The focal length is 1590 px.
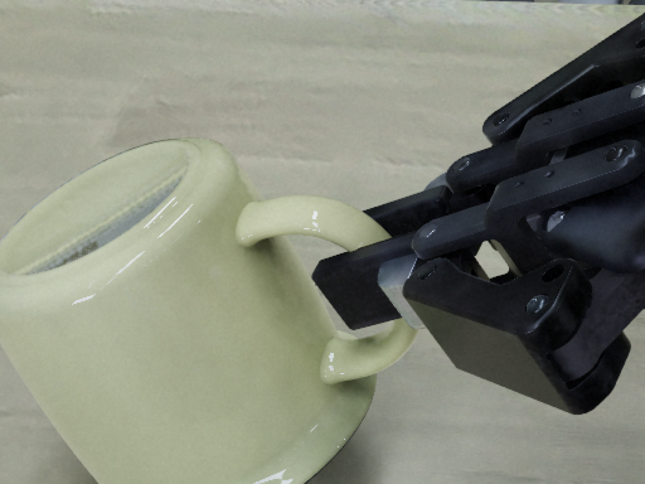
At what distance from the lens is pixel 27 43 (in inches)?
28.10

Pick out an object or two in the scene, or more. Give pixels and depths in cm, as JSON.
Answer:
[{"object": "yellow cup", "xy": [232, 367], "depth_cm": 43.6}]

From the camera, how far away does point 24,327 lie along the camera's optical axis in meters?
0.431

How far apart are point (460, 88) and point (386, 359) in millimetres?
228

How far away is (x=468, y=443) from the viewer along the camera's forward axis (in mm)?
506

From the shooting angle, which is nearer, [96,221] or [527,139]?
[527,139]

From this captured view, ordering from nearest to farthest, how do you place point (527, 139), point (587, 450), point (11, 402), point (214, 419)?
1. point (527, 139)
2. point (214, 419)
3. point (587, 450)
4. point (11, 402)

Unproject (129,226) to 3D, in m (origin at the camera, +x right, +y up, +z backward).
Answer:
(-0.053, 0.004, -0.437)

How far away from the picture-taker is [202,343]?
0.430m

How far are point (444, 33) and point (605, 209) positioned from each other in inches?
12.88

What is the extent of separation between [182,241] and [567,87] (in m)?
0.112

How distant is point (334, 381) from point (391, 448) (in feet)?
0.191

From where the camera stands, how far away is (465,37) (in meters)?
0.682

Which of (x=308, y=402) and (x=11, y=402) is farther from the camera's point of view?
(x=11, y=402)

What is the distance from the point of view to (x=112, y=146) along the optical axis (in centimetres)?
64.7

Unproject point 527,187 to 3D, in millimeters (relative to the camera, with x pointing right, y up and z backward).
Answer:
(49, 13, -384)

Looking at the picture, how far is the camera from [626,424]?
0.505m

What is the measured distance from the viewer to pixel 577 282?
351mm
